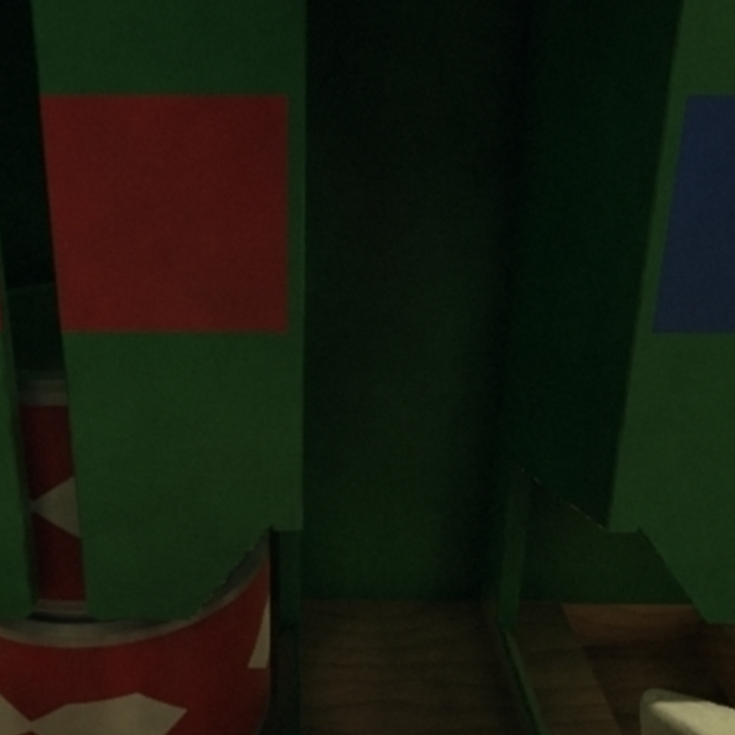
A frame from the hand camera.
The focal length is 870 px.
What about the spot at pixel (351,429), within 6.3 cm of the jaw tips? Reply YES or NO.
NO.
